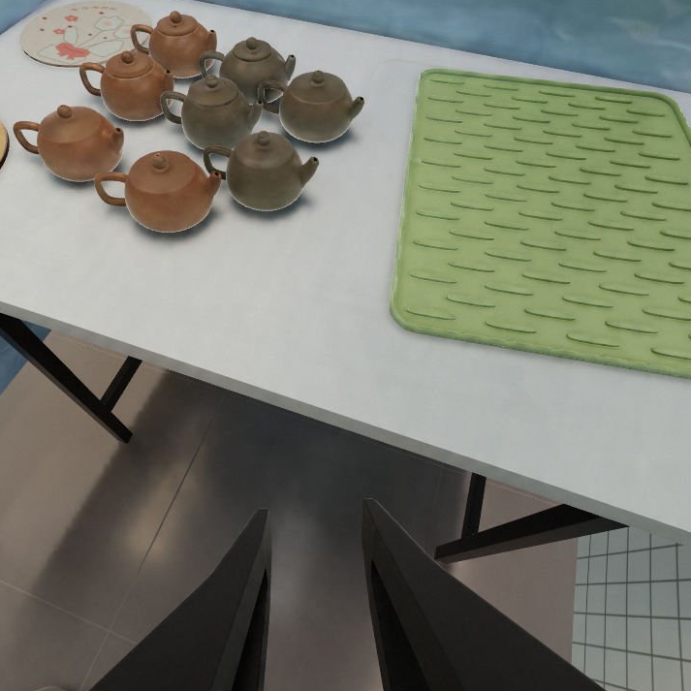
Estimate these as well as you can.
How broad is the dark brown teapot lid at 250,154, in meters? Answer: 0.032 meters.
The dark brown teapot lid at 250,154 — real length, in meters? Answer: 0.053 meters.
How far from the dark brown teapot at 329,121 is the dark brown teapot lid at 250,154, in meters? Answer: 0.114 meters.
How far into the scene is the green drying mat at 494,223, counting from the camera, in meters? Answer: 0.394 meters.
